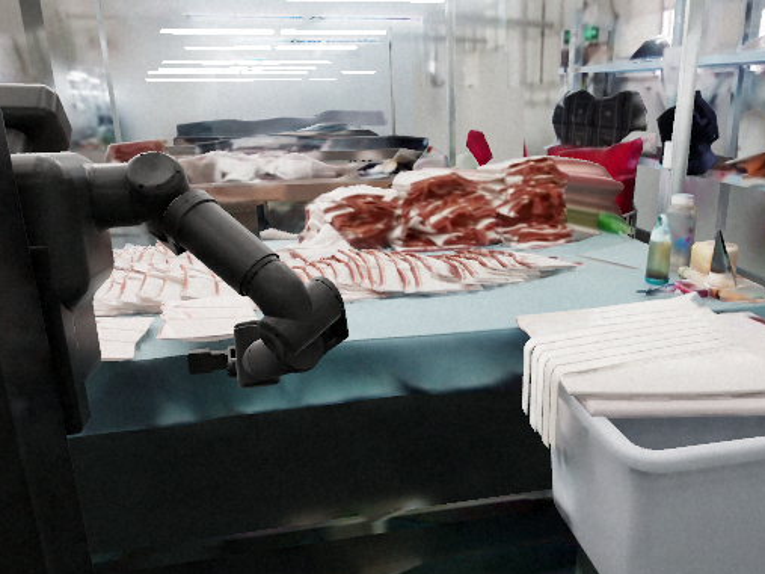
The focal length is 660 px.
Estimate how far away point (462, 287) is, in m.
2.006
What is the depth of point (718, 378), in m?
1.388
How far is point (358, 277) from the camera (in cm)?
198.8
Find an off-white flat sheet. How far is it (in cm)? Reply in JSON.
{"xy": [699, 325], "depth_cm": 166.5}
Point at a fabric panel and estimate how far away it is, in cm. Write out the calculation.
Pixel: (218, 320)
Opposite edges: (164, 323), (254, 315)
Span in the image = √((254 − 164)² + (323 − 315)²) = 90 px
True span ≈ 20.4 cm
Distance from the camera = focal length × true span ÷ span in the image = 660 × 20.4 ÷ 90 = 149.6 cm
